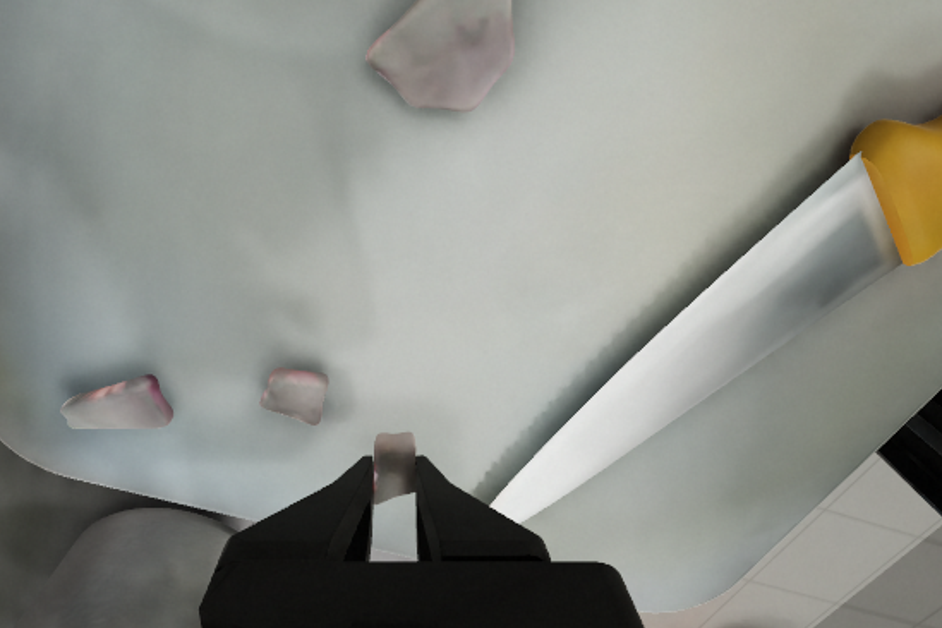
the knife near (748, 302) lateral position vs fingertips: 11.2 centimeters right
viewer distance to the knife: 17.9 centimeters
the knife vertical alignment error from the gripper's centerline, hand camera: 4.8 centimeters up
